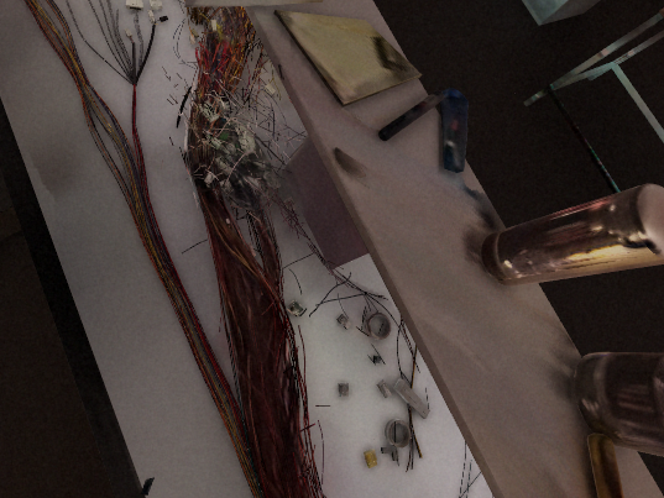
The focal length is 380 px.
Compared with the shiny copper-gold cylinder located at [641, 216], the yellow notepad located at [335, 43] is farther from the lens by 5.0 in.
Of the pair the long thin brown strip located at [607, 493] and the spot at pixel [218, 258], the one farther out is the spot at pixel [218, 258].
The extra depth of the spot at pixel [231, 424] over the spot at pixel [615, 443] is 7.2 in.
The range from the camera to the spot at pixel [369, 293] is 31.8 in.
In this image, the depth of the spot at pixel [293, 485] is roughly 26.1 in.
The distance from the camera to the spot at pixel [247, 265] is 27.9 in.
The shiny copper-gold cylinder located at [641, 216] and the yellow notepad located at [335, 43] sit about 14.0 in from each other.
